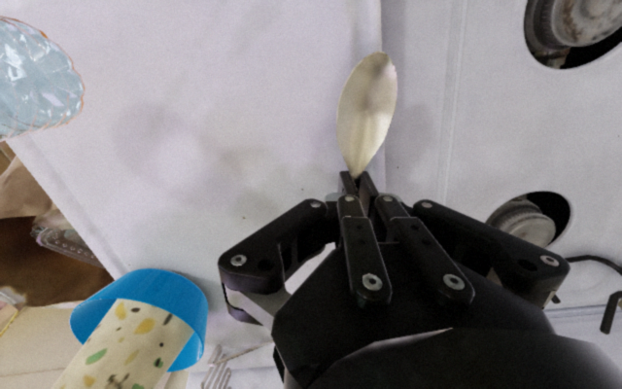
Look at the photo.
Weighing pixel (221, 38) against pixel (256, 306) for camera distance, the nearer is pixel (256, 306).
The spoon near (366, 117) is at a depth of fifteen centimetres.
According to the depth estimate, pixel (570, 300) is thirty-three centimetres from the camera.
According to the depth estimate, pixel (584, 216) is thirty centimetres from the camera.
